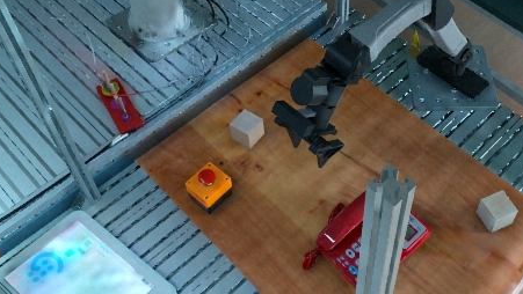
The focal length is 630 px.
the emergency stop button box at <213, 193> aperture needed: 9cm.
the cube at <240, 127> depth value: 153cm.
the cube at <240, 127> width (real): 8cm.
